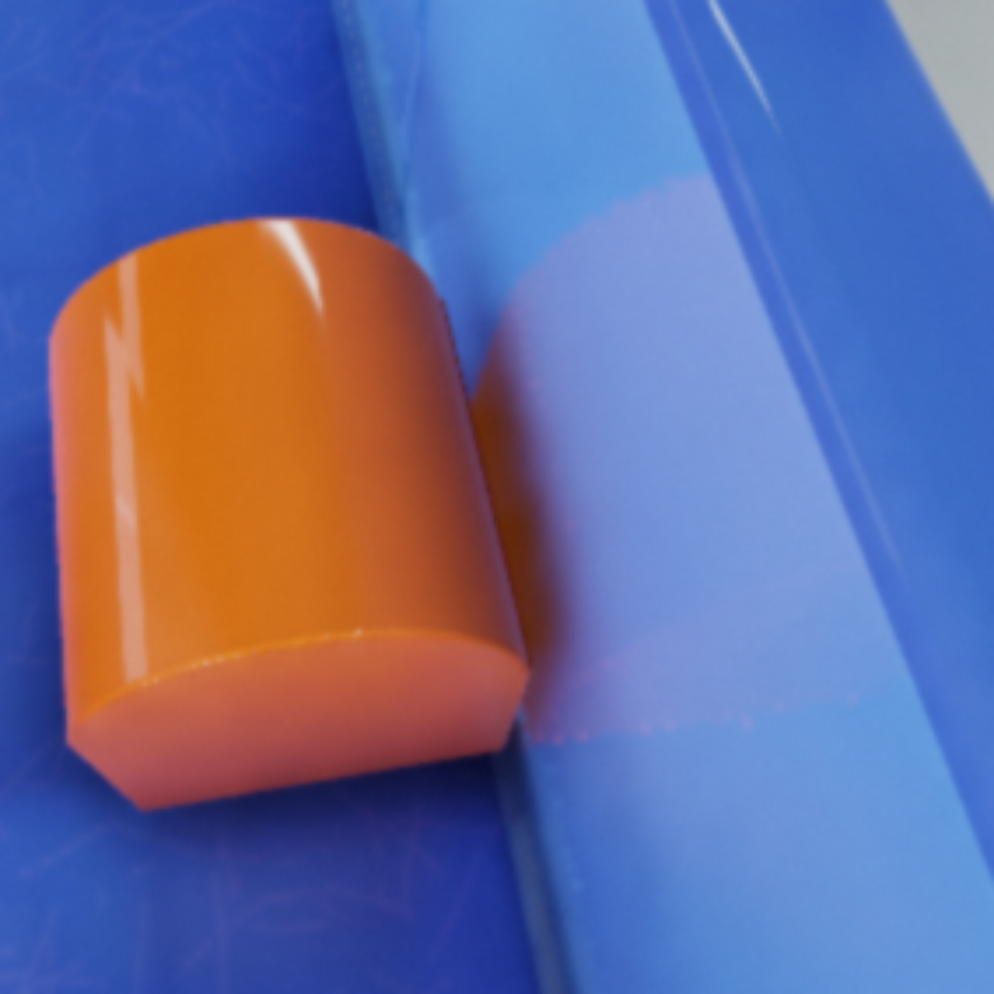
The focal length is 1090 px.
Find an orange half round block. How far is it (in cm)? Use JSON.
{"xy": [190, 456], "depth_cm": 6.8}
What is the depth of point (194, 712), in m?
0.07
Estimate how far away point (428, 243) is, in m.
0.10
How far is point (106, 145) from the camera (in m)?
0.12
